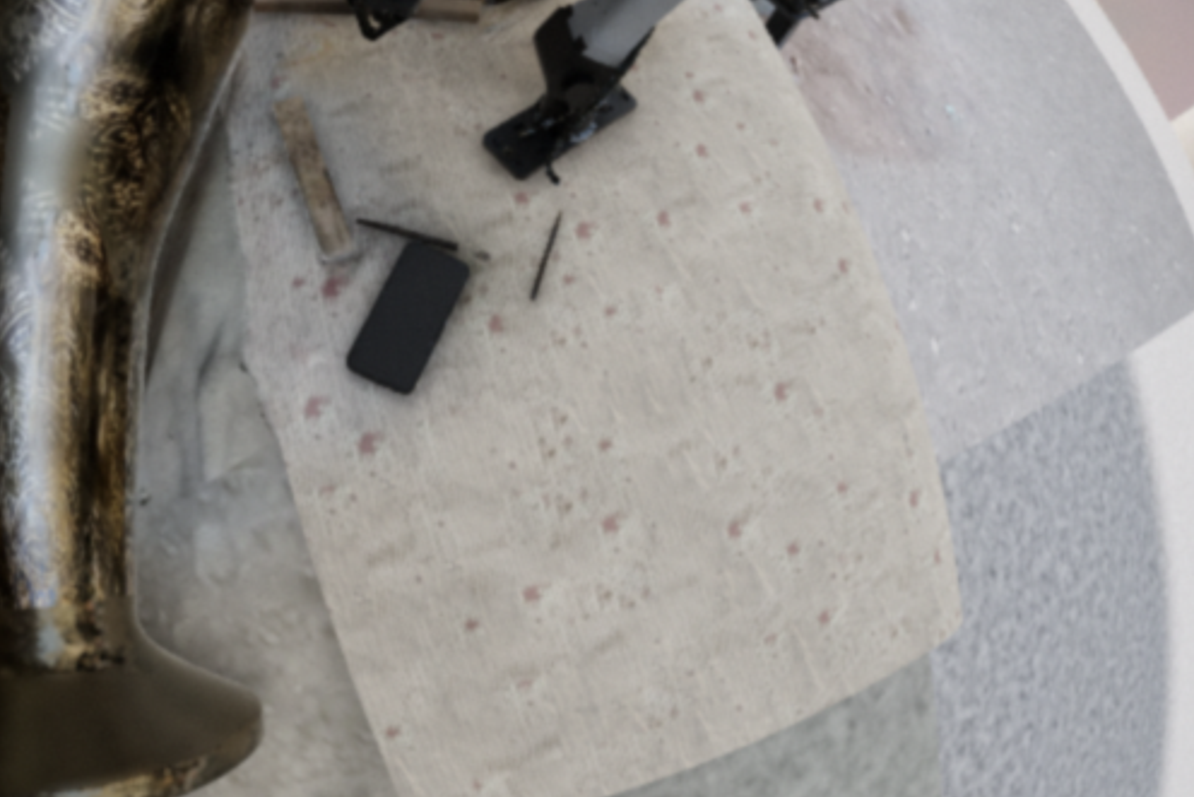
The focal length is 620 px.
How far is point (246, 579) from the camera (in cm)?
51.7
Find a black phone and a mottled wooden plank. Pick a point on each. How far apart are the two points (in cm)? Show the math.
Black phone: pixel (403, 331), depth ~ 58.8 cm
Mottled wooden plank: pixel (297, 126), depth ~ 62.5 cm
Offset across the image ~ 27.1 cm
Depth offset = 62.5 - 58.8 = 3.7 cm
Total distance = sqrt(offset across the image**2 + depth offset**2) = sqrt(27.1**2 + 3.7**2) = 27.4 cm
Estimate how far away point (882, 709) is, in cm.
57.6
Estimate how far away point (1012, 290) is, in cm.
133.4
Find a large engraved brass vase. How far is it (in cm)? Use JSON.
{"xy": [92, 87], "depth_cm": 35.3}
